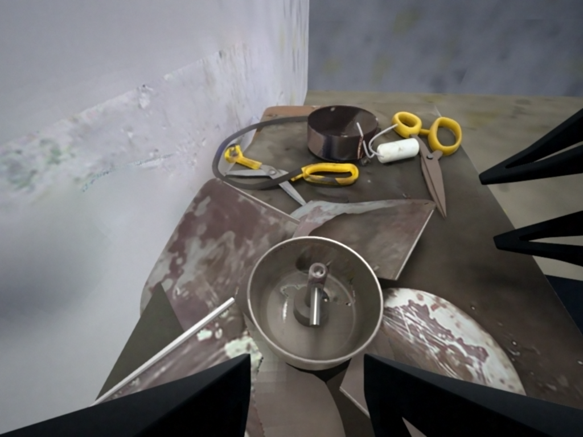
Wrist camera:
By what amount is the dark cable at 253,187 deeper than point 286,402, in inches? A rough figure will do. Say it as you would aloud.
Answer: Seven inches
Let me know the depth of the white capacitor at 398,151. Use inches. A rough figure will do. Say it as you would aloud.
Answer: Fourteen inches
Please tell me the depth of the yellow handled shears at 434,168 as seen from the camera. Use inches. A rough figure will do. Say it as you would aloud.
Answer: Thirteen inches
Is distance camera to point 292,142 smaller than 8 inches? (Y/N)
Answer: N
